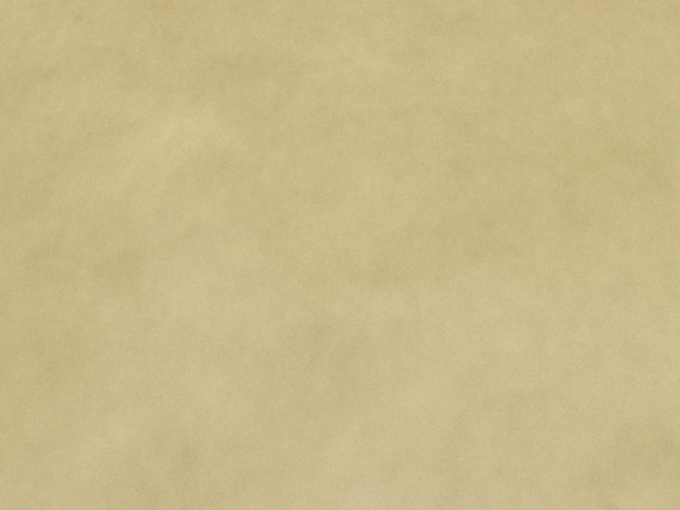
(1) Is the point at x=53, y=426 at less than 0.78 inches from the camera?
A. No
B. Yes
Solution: A
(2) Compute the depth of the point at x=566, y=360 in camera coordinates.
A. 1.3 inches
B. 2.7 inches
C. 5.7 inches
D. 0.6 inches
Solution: A
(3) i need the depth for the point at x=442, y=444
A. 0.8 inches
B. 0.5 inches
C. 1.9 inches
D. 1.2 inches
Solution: D
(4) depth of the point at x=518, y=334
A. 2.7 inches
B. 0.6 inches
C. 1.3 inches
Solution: C
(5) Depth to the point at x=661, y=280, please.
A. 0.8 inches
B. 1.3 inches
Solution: B
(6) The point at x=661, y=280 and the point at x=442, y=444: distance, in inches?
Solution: 0.4 inches
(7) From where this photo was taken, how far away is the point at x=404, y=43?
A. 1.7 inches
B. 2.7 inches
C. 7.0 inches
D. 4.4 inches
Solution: A
